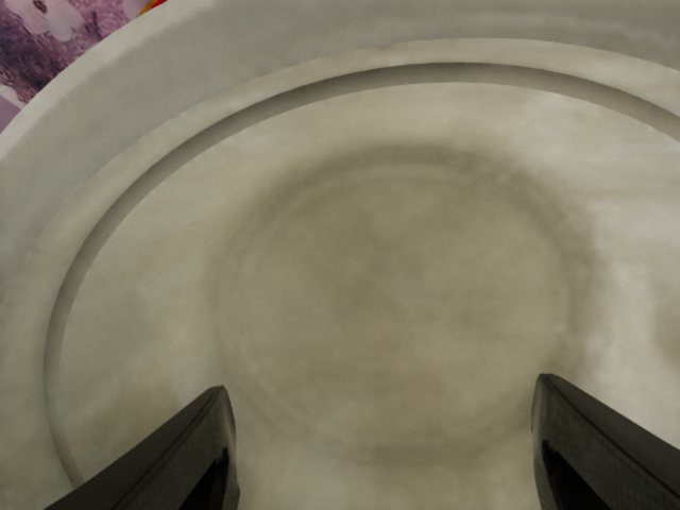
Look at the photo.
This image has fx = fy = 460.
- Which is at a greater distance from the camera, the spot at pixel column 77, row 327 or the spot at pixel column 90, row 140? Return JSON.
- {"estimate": "spot at pixel column 77, row 327"}
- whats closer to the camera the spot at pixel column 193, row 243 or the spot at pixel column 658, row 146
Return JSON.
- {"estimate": "spot at pixel column 658, row 146"}
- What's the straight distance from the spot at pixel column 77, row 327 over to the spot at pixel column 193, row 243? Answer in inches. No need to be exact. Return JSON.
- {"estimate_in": 1}
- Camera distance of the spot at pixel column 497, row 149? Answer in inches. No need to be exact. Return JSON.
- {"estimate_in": 4}
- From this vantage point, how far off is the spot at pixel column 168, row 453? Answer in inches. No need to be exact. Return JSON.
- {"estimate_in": 3}
